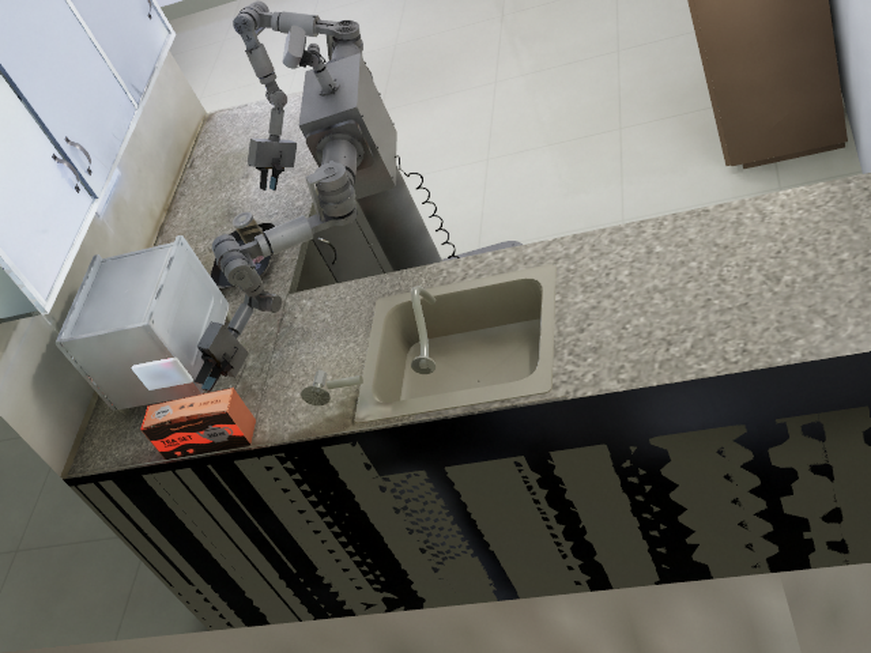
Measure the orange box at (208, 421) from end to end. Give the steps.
True size ≈ 28.7 cm
Opposite edges: (144, 435), (251, 413)
Apparent size = √((251 − 144)² + (435 − 413)²) = 109 px
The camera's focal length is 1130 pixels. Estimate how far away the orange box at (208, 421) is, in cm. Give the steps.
Distance from the camera = focal length × true size ÷ apparent size = 1130 × 28.7 ÷ 109 = 297.5 cm
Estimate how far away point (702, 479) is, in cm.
291.6
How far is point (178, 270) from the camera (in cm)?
317.2
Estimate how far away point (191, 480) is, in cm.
314.2
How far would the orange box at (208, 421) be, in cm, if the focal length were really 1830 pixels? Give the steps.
Distance from the camera = focal length × true size ÷ apparent size = 1830 × 28.7 ÷ 109 = 481.8 cm
